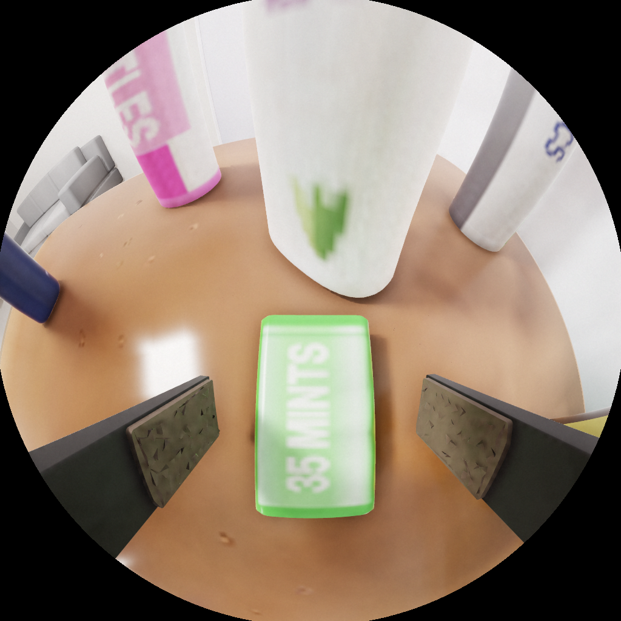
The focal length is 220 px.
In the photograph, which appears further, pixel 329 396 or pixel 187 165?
pixel 187 165

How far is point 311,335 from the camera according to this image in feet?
0.286

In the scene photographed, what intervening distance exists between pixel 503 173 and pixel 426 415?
0.532ft

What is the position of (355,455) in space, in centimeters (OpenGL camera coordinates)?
(1.7, -5.4, -6.7)

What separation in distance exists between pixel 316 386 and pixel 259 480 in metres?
0.044

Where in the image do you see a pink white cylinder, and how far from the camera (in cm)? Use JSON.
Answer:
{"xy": [176, 133], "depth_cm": 10.4}

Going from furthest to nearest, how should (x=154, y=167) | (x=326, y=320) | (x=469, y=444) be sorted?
(x=154, y=167)
(x=326, y=320)
(x=469, y=444)

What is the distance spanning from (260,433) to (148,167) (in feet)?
0.681

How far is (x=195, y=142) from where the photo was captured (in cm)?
12.3

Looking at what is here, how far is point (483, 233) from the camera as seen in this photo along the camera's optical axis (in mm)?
131

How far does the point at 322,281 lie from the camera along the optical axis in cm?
11.3

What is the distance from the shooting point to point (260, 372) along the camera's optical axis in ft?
0.268

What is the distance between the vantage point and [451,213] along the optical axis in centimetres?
15.5

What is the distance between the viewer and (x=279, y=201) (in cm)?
8.5

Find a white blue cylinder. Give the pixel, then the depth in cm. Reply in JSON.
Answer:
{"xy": [511, 196], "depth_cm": 9.2}

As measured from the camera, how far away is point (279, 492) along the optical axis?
60mm

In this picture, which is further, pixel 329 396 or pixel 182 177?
pixel 182 177

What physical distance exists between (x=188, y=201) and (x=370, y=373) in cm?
20.1

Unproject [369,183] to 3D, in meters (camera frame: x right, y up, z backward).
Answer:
(0.018, 0.038, -0.055)
